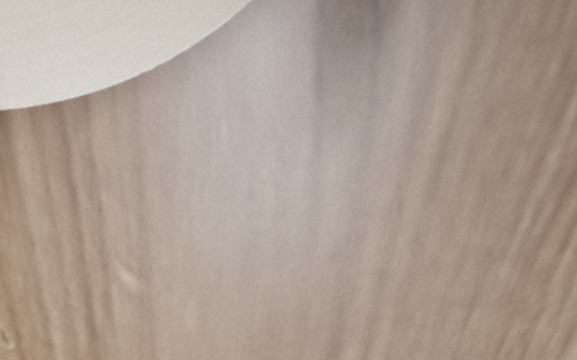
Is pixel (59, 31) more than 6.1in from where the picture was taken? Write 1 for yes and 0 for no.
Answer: 0
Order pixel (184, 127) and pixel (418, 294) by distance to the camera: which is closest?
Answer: Pixel (184, 127)
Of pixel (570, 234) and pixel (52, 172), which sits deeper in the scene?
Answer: Pixel (570, 234)
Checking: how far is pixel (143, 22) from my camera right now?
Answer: Around 4.4in
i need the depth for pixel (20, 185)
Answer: Around 6.0in
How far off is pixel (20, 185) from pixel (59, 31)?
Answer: Around 2.0in
